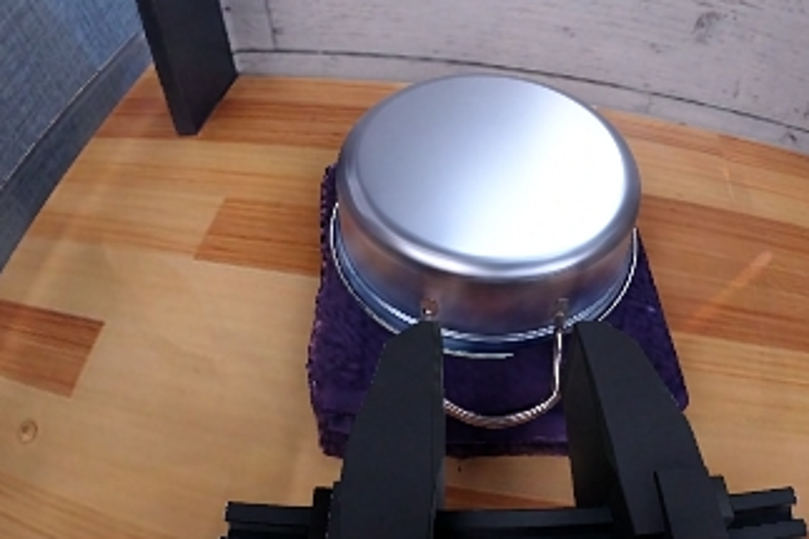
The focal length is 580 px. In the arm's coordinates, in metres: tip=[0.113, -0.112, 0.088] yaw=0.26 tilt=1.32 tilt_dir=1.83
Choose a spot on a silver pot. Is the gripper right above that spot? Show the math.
Silver pot: pixel (507, 166)
Where the gripper would land: (493, 422)
Error right in the image ≈ 0.003 m
Error up in the image ≈ 0.059 m
Image right, in the arm's axes = (cos(yaw), sin(yaw)) = (cos(0.26), sin(0.26)) = (0.966, 0.257)
Image up, in the arm's axes = (-sin(yaw), cos(yaw)) = (-0.257, 0.966)
Move = error right * image right + error up * image up = 0.003 * (0.966, 0.257) + 0.059 * (-0.257, 0.966) = (-0.012, 0.058) m
Target = tip + move = (0.113, -0.112) + (-0.012, 0.058) = (0.101, -0.054) m
Distance to move = sqrt((-0.012)^2 + 0.058^2) = 0.059 m
Lined up (within 0.02 m)? 0.059 >= 0.02, so no
